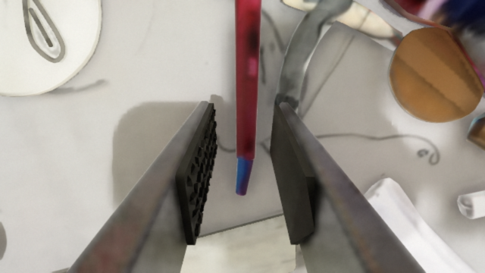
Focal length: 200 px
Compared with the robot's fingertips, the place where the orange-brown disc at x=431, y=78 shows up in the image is higher.
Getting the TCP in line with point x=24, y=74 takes 11.6 cm left and 2.0 cm up.
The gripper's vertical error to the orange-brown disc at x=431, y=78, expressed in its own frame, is 1.8 cm up.
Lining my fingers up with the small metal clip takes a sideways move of 11.0 cm left.
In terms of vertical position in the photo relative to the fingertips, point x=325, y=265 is further down.
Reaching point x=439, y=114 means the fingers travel 10.7 cm right, 0.0 cm up and 1.7 cm forward.
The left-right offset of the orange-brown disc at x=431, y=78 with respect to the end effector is 10.2 cm right.
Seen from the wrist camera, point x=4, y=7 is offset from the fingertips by 12.6 cm left.
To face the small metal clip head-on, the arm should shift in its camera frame up.
